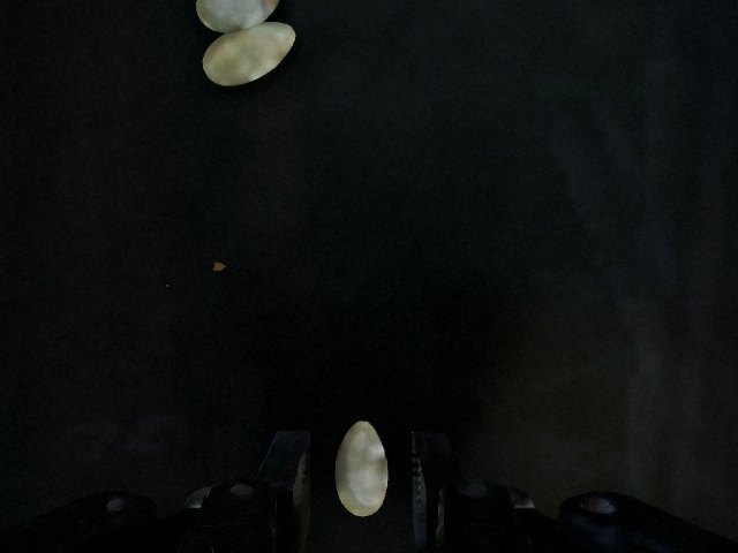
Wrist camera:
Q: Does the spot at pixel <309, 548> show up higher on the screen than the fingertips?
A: No.
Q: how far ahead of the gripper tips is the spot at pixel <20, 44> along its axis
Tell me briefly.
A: The spot at pixel <20, 44>: 0.7 cm.
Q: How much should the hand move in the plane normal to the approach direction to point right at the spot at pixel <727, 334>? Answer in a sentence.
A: To line the gripper up with the spot at pixel <727, 334> in its own frame, it should move 8.6 cm to the right and 3.1 cm up.
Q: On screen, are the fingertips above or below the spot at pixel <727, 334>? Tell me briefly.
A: In the photo, the fingertips are below the spot at pixel <727, 334>.
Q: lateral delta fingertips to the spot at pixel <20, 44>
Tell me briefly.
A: For the spot at pixel <20, 44>: 7.8 cm to the left.
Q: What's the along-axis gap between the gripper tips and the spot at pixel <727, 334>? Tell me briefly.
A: 0.7 cm forward.
